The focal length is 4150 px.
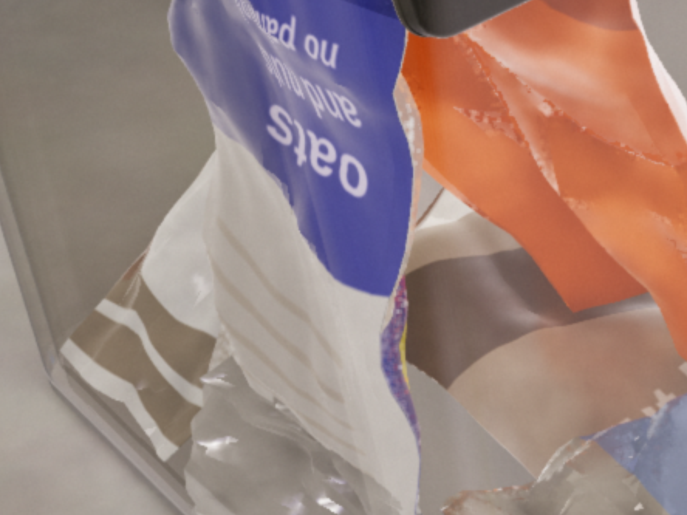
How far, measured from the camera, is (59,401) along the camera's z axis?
0.624 m

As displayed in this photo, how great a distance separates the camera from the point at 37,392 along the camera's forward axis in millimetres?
627

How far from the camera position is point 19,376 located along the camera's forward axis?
0.631 metres

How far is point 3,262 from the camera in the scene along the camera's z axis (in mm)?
660

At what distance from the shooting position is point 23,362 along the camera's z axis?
63.4cm

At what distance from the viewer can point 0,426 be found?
621mm

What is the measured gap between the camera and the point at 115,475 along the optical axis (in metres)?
0.605

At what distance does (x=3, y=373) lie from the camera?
2.076 ft

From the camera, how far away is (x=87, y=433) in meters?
0.615
